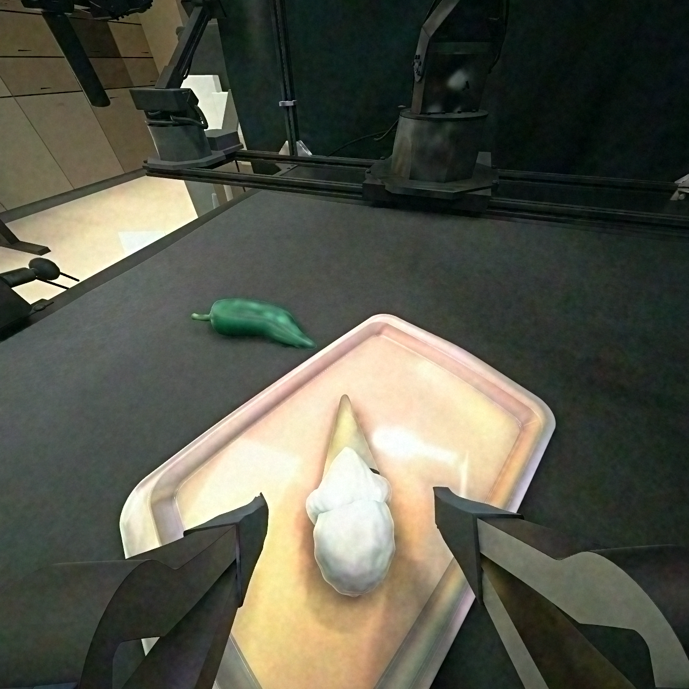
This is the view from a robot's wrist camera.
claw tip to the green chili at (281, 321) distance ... 6.1 inches
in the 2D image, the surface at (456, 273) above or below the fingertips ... above
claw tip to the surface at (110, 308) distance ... 11.7 inches
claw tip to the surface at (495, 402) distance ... 5.0 inches
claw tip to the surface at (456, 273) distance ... 10.7 inches
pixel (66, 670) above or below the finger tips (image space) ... below
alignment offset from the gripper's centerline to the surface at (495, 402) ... right 3.9 inches / up 1.6 inches
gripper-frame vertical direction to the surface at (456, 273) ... up
